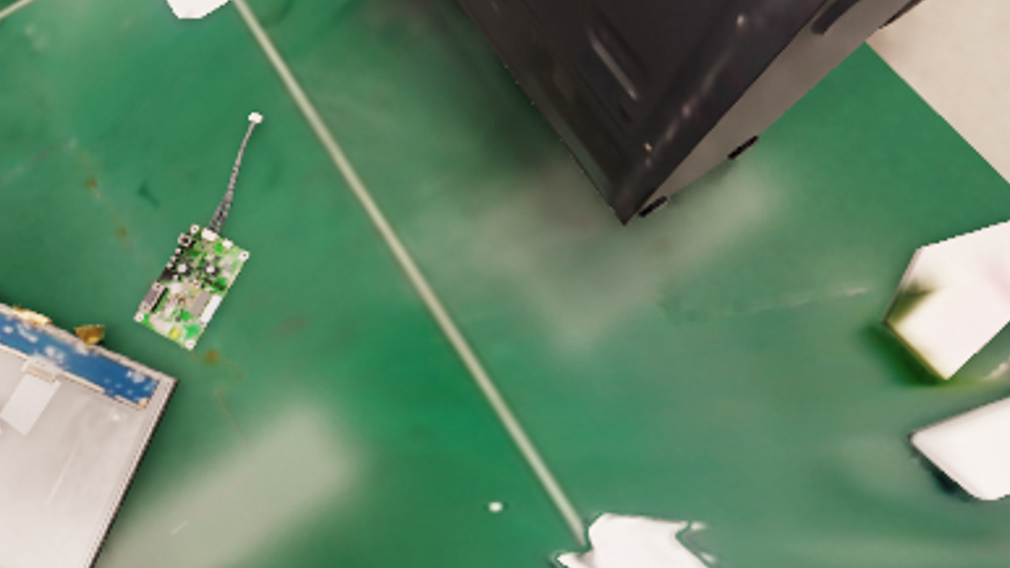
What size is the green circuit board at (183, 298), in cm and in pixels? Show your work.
Physical size ≈ 11.4 cm
Edges: (163, 334), (219, 238)
Size in the image = sqrt((219 - 163)^2 + (334 - 238)^2) = 111 px
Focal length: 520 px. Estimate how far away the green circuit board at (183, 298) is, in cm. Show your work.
Distance from the camera = focal length * physical size / size in the image = 520 * 11.4 / 111 = 53.4 cm
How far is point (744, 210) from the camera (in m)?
0.550
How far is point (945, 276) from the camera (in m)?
0.519
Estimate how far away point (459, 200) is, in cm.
55.8
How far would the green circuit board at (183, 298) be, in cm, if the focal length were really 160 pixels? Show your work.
Distance from the camera = focal length * physical size / size in the image = 160 * 11.4 / 111 = 16.4 cm
